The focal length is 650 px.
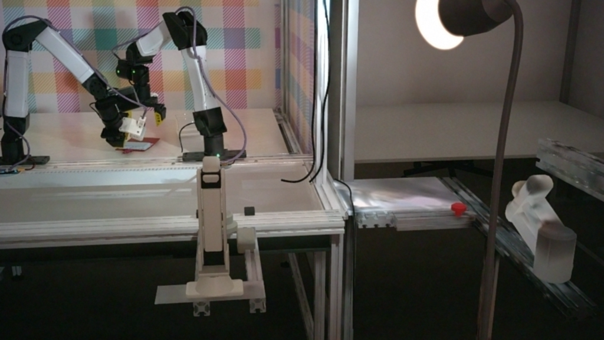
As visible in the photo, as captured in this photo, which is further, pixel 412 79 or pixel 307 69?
pixel 412 79

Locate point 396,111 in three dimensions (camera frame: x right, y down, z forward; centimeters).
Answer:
(40.2, -24.6, 274.9)

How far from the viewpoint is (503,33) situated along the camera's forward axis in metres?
2.875

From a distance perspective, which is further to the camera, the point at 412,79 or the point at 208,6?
the point at 412,79

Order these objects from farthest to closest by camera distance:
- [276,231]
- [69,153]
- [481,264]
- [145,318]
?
1. [481,264]
2. [145,318]
3. [69,153]
4. [276,231]

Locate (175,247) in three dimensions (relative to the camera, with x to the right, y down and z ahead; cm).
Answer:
(-31.8, 19.4, 162.9)

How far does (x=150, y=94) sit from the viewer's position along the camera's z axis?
222.6 centimetres

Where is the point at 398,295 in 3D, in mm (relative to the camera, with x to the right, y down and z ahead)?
(415, 539, 2787)

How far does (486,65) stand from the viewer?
2.910 m

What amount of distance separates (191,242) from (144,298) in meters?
1.210

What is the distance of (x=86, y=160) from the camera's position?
6.764 ft

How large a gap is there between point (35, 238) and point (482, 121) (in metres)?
1.756

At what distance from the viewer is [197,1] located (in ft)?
8.744

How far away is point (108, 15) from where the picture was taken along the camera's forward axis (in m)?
2.639

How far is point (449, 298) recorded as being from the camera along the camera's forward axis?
276.0cm

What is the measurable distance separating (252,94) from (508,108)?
76.53 inches

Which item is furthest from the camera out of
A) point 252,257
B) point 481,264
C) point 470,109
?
point 481,264

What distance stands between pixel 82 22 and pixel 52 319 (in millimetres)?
1198

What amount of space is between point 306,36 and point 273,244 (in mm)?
851

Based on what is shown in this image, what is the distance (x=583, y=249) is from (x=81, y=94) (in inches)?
89.18

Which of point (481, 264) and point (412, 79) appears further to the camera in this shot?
point (481, 264)

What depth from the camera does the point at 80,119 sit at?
258.3cm

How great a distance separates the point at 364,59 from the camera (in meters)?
2.832
